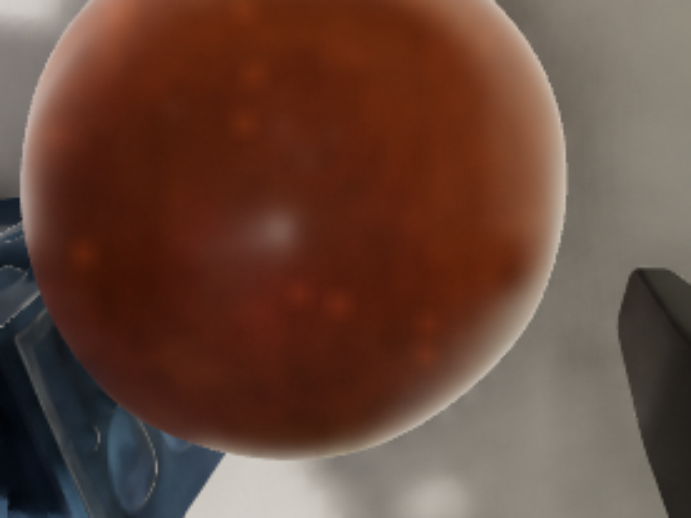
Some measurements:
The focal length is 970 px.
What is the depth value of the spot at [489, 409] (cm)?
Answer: approx. 18.4 cm
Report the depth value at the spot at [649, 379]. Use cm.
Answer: approx. 11.4 cm
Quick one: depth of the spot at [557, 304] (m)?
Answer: approx. 0.168 m
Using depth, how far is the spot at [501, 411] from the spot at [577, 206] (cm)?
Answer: approx. 4.5 cm
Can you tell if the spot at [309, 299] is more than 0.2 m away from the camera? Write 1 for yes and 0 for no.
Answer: 0
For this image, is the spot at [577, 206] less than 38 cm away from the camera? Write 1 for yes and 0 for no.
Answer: 1
